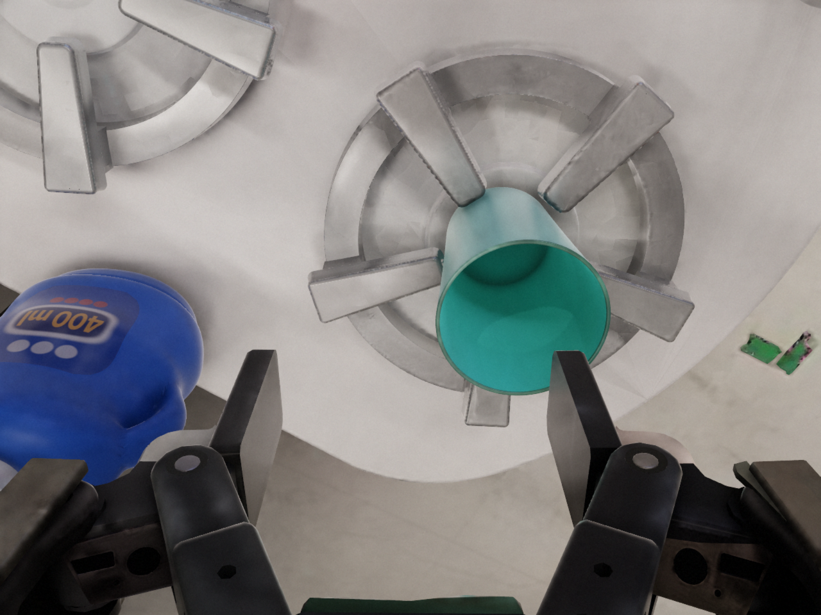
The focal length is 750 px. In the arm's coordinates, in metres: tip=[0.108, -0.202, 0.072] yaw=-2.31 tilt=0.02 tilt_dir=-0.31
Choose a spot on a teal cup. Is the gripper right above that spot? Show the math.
Teal cup: at (544, 290)
Where the gripper would land: (416, 218)
Offset right in the picture ≈ 0.044 m
Offset up in the picture ≈ -0.017 m
Picture right, in the arm's axes = (cos(yaw), sin(yaw)) = (cos(-2.31), sin(-2.31)) = (-0.674, -0.739)
Picture up, in the arm's axes = (-sin(yaw), cos(yaw)) = (0.739, -0.674)
Move = offset right × picture right + offset up × picture up = 0.044 × (-0.674, -0.739) + (-0.017) × (0.739, -0.674) = (-0.042, -0.021) m
New position = tip + move = (0.108, -0.202) + (-0.042, -0.021) = (0.066, -0.223) m
Distance to move = √((-0.042)² + (-0.021)²) = 0.047 m
Lined up (within 0.02 m)? 0.047 ≥ 0.02, so no
